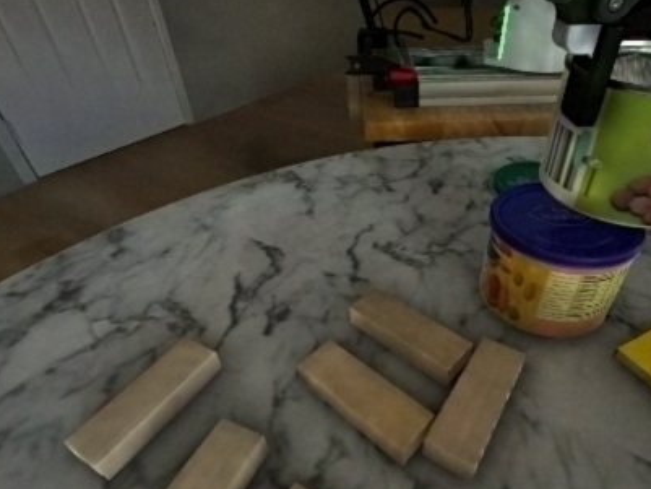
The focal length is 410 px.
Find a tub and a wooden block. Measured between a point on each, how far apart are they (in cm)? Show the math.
Tub: pixel (525, 281), depth ≈ 23.8 cm
Wooden block: pixel (474, 413), depth ≈ 20.2 cm
Difference across the image ≈ 7.5 cm
Depth difference = 23.8 - 20.2 = 3.6 cm
Total distance = sqrt(difference across the image^2 + depth difference^2) = sqrt(7.5^2 + 3.6^2) = 8.3 cm
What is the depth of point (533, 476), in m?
0.193
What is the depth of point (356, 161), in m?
0.460
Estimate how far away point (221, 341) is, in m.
0.262
